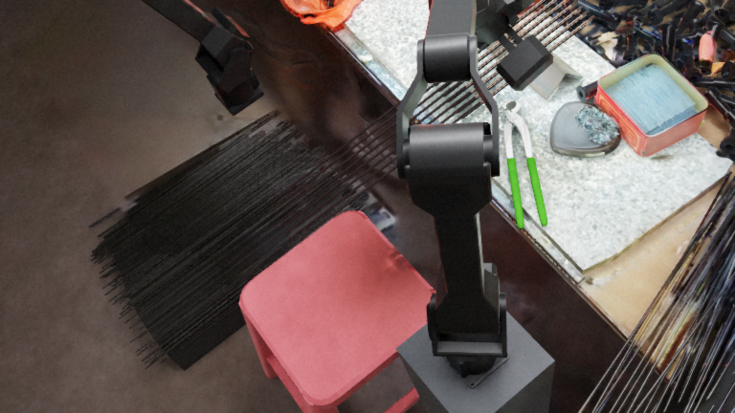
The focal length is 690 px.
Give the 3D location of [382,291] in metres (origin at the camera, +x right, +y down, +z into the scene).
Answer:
(0.027, 0.156, 1.264)

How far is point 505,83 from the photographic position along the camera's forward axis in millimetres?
1022

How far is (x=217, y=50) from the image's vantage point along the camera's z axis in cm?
102.5

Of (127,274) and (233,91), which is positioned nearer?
(233,91)

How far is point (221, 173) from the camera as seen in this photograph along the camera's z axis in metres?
2.026

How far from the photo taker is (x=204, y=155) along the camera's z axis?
6.869 ft

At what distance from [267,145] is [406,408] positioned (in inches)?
36.65

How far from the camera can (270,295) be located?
1304 mm

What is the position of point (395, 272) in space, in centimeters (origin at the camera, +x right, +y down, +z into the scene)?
(5.3, 12.4, 127.7)

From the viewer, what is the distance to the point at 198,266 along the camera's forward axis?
68.69 inches

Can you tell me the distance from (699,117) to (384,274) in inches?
23.67

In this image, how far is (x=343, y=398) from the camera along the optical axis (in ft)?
3.937

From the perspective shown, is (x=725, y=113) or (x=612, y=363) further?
(x=725, y=113)

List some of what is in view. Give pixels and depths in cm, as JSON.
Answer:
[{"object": "gray dish", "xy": [565, 144], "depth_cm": 96.5}, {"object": "red tin", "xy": [687, 124], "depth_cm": 92.3}, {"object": "green handled pliers", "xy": [506, 107], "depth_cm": 101.9}, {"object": "red stool", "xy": [322, 315], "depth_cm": 126.2}, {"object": "black plastic tube", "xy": [689, 56], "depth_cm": 98.6}]

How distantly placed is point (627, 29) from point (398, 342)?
0.634 metres

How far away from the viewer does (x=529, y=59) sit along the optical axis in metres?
0.836

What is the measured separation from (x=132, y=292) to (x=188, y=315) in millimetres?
171

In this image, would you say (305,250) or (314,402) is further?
(305,250)
